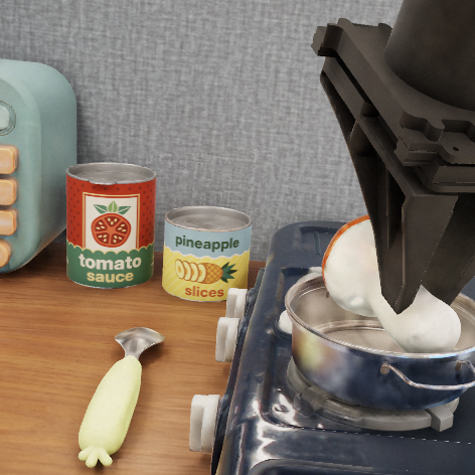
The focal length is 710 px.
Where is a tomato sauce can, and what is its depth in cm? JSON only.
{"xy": [105, 198], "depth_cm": 50.9}
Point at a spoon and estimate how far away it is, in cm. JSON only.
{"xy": [113, 402], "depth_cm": 35.2}
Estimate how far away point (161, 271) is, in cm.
57.9
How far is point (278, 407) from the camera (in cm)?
31.6
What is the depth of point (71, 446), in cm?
34.1
